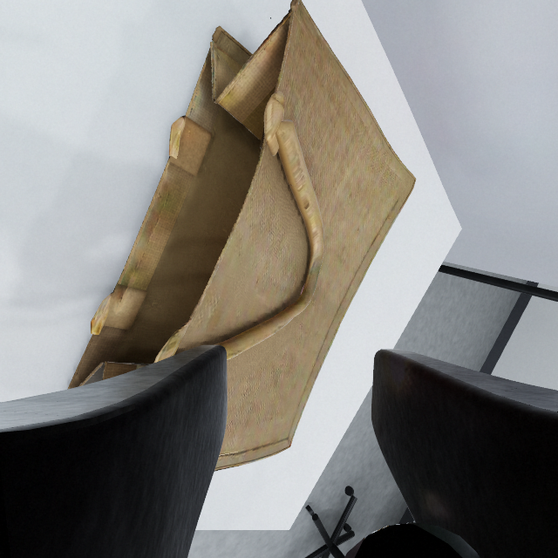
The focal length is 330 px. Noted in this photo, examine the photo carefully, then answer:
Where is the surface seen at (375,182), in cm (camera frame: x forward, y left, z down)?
(37.5, -11.1, -11.1)

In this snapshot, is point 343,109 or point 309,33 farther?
point 343,109

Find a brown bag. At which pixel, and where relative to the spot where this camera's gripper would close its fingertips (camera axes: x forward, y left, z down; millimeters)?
(258,203), offset (135, 19, -81)

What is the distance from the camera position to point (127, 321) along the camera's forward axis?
303mm

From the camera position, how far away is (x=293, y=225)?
0.285 meters

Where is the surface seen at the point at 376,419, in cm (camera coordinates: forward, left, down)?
(8.2, -2.5, 3.6)

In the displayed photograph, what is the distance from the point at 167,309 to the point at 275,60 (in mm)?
238

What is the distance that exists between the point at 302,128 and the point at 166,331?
23.2 cm

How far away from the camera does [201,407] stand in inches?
2.43

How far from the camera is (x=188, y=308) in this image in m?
0.340

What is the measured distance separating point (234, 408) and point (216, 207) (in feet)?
0.649

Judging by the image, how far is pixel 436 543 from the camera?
0.015 m

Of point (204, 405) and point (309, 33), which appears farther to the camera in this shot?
point (309, 33)

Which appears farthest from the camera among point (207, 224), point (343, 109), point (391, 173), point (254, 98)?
point (391, 173)

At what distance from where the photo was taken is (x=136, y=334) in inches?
12.40

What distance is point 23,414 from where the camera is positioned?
0.030 meters

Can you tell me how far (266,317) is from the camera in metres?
0.299

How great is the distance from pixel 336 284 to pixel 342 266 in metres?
0.023
